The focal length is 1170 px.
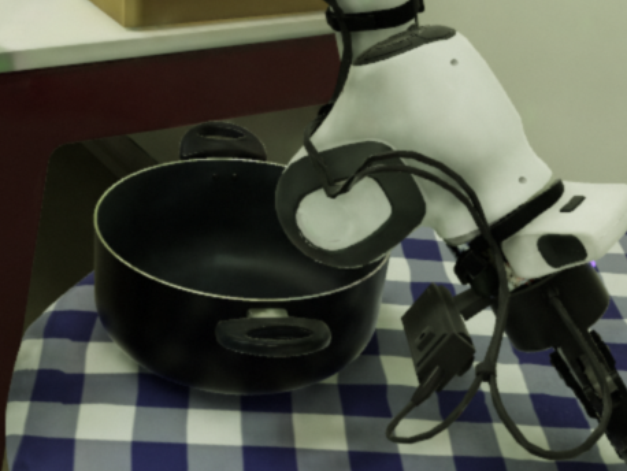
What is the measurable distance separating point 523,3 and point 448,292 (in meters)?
0.936

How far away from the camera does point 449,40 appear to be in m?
0.749

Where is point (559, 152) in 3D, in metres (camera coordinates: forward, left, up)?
(1.683, -0.352, 0.119)

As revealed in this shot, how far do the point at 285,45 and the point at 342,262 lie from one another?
1.038 meters

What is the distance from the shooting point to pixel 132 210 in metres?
1.029

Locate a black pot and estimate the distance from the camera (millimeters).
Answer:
[247,303], 857 millimeters

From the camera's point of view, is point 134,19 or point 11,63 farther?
point 134,19

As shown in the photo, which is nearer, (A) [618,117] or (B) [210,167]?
(B) [210,167]

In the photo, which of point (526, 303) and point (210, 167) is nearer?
point (526, 303)

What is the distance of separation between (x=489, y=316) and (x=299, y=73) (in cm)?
84.4

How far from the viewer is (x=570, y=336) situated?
30.55 inches

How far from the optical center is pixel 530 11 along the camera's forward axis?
168.0cm

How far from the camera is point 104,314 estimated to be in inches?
36.70

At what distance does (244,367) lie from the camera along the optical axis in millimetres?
886

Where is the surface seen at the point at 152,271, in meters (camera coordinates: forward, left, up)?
(1.061, 0.146, -0.033)

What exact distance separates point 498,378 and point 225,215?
0.294 metres

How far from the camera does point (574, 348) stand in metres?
0.778

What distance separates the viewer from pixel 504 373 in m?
1.000
